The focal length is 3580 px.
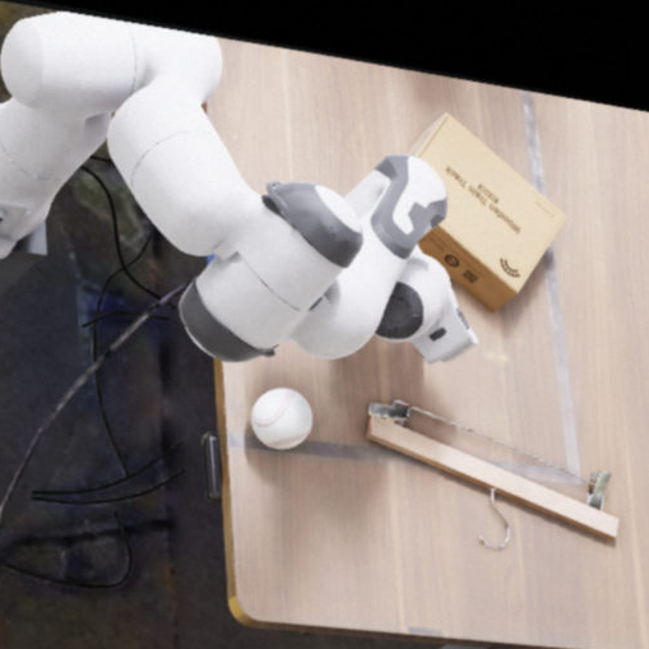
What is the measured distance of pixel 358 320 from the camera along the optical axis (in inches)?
150.87

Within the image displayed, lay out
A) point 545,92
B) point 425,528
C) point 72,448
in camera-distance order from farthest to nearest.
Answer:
point 72,448, point 425,528, point 545,92

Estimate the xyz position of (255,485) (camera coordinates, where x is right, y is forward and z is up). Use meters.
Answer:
(-0.081, 4.245, -0.190)

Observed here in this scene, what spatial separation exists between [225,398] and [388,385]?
0.230m

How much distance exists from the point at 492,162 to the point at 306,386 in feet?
1.336

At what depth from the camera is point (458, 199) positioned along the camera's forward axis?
14.652ft

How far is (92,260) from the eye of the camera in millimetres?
5308

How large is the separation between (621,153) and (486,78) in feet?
7.001

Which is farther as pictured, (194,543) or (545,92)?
(194,543)

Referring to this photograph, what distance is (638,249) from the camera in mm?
4663

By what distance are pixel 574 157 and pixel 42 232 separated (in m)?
0.808

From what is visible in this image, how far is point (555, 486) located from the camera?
14.608 feet

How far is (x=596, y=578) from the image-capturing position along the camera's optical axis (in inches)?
174.34

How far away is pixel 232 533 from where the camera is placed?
420.7 centimetres

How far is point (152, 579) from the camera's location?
5149 mm

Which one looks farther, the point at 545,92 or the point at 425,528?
the point at 425,528

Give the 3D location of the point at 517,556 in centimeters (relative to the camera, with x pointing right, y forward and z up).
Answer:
(23.6, 438.4, -28.4)
